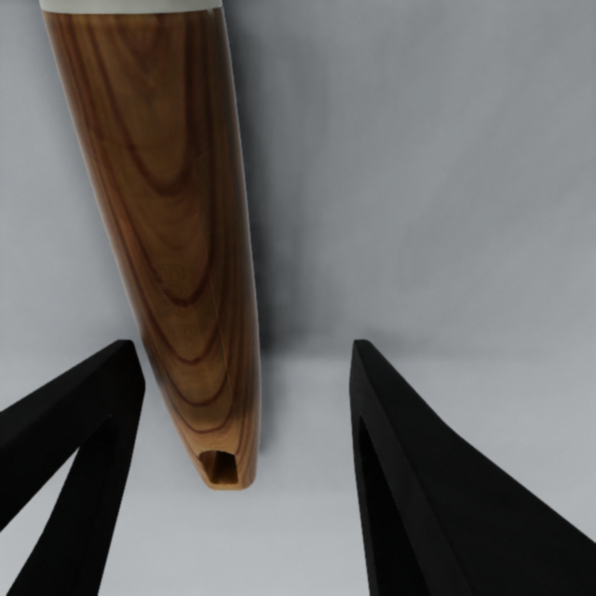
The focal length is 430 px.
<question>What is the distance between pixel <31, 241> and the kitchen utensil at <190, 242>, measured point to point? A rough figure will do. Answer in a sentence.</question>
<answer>Pixel <31, 241> and the kitchen utensil at <190, 242> are 4 cm apart.</answer>
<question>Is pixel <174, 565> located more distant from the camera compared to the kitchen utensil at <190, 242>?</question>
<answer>Yes</answer>
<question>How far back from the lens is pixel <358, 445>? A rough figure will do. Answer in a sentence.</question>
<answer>The z-distance from the camera to pixel <358, 445> is 8 cm.</answer>
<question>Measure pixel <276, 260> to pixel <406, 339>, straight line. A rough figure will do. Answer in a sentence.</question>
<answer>The segment joining pixel <276, 260> and pixel <406, 339> has a length of 4 cm.</answer>
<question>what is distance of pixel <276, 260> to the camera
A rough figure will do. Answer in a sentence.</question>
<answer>The range from the camera to pixel <276, 260> is 9 cm.</answer>
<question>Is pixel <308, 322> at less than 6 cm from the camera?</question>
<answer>No</answer>
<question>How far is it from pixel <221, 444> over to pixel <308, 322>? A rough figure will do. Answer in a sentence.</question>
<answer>The estimated distance from pixel <308, 322> to pixel <221, 444> is 4 cm.</answer>
